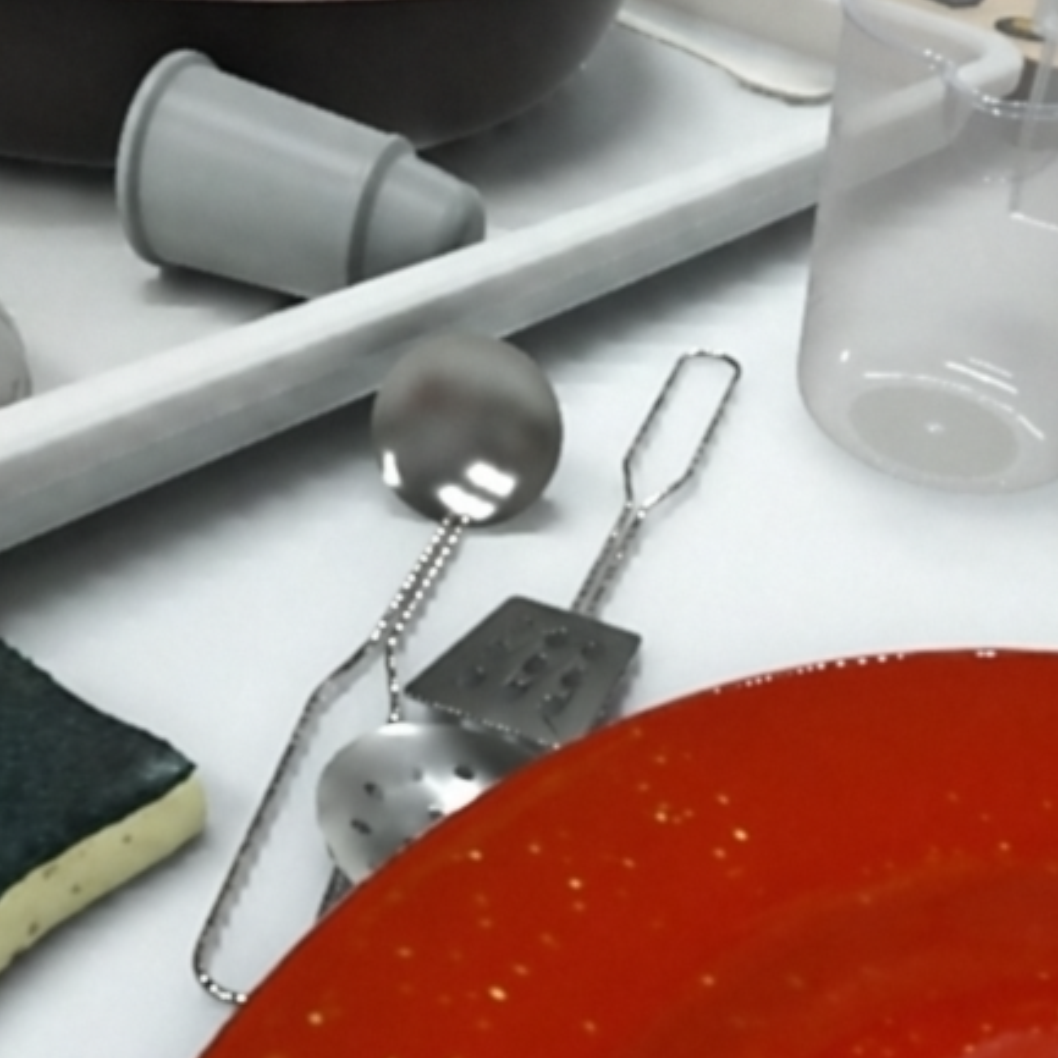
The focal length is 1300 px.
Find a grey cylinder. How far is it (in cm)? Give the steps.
Position in the image: (269, 167)
Edges: (262, 285), (332, 114)
Size in pixels = √((332 - 262)² + (285 - 114)²) = 185 px
Actual size ≈ 3.9 cm
Distance = focal length × actual size / size in pixels = 1300 × 3.9 / 185 = 27.4 cm
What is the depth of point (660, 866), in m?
0.168
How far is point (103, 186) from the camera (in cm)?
33.2
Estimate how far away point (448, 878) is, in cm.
15.8
